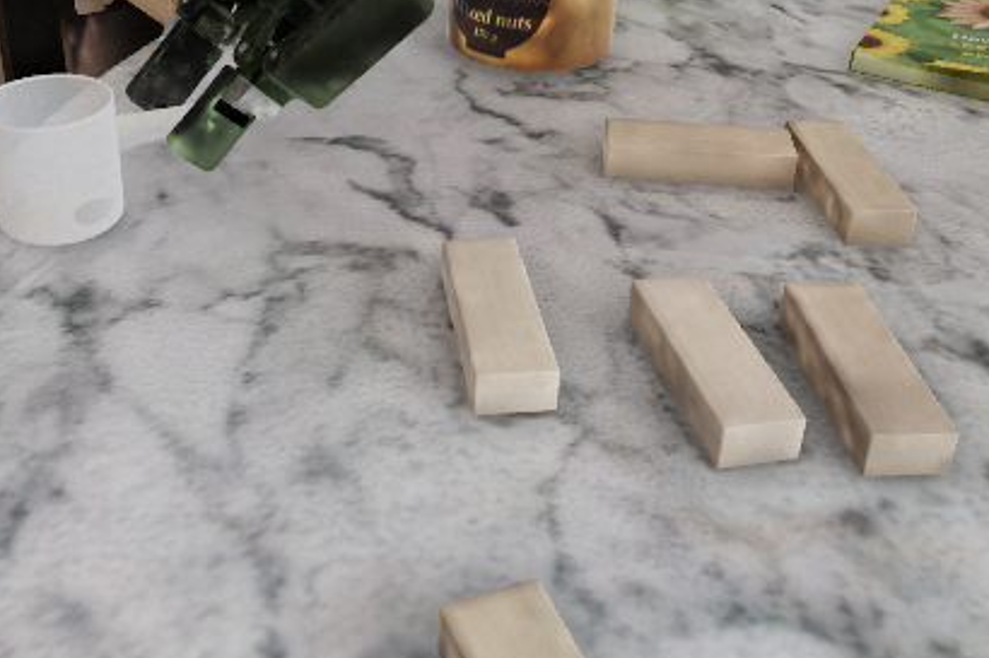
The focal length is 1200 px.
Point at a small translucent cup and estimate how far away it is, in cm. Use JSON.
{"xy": [71, 128], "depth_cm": 41.1}
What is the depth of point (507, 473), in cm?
33.6
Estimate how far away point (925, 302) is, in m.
0.416
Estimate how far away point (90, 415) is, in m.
0.353
